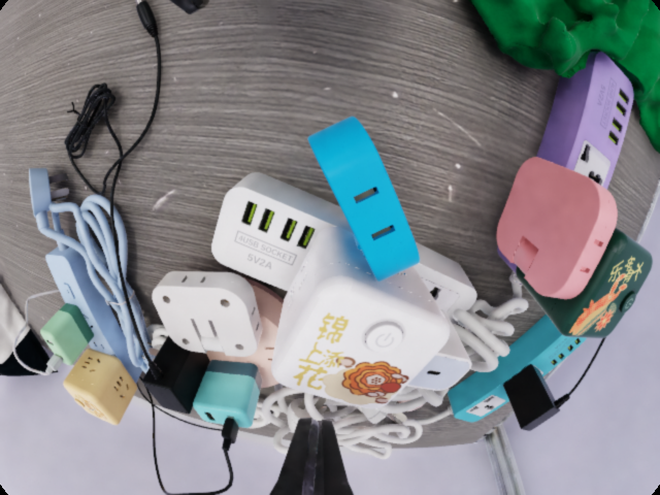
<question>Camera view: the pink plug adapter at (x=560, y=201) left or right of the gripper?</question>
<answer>Right</answer>
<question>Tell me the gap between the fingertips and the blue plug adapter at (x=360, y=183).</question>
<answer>8.6 cm</answer>
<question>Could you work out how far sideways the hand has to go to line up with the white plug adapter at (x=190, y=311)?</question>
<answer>7.9 cm to the left</answer>
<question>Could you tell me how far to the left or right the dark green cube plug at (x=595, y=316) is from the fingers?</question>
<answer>13.1 cm to the right</answer>
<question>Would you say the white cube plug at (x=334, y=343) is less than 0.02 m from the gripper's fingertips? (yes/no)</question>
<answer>No</answer>
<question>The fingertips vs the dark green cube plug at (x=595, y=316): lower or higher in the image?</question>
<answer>Lower</answer>
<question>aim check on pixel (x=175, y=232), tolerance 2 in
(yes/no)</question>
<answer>No</answer>
